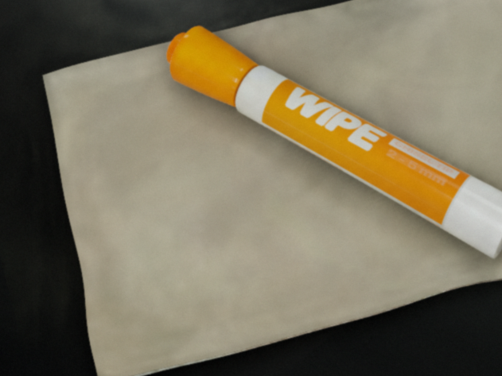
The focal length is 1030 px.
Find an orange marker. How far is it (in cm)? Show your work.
Pixel: (320, 132)
Endpoints: (362, 181), (390, 133)
Apparent size = √((390 - 362)² + (181 - 133)²) = 56 px
Physical size ≈ 1.7 cm
Distance = focal length · physical size / apparent size = 1030 · 1.7 / 56 = 31.3 cm
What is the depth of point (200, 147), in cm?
32.3
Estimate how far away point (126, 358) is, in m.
0.292
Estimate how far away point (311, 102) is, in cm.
30.9
